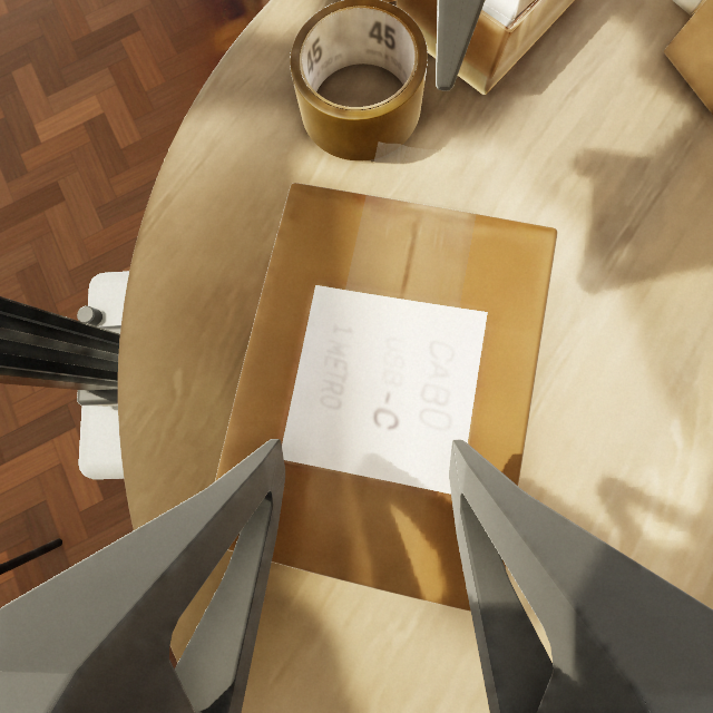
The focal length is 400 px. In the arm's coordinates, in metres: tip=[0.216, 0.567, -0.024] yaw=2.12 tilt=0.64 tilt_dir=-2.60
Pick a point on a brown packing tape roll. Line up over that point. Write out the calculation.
Brown packing tape roll: at (314, 51)
Spot straight below the gripper: (368, 447)
Offset right in the picture ≈ -0.037 m
Offset up in the picture ≈ 0.270 m
Picture right, in the arm's axes = (cos(yaw), sin(yaw)) = (cos(2.12), sin(2.12)) = (-0.522, 0.853)
Picture up, in the arm's axes = (-sin(yaw), cos(yaw)) = (-0.853, -0.522)
Move = offset right · picture right + offset up · picture up = -0.037 · (-0.522, 0.853) + 0.270 · (-0.853, -0.522) = (-0.211, -0.173) m
Goal = tip + move = (0.216, 0.567) + (-0.211, -0.173) = (0.005, 0.394) m
Distance to move = √((-0.211)² + (-0.173)²) = 0.273 m
Lined up to begin with (within 0.02 m)? 0.273 ≥ 0.02, so no
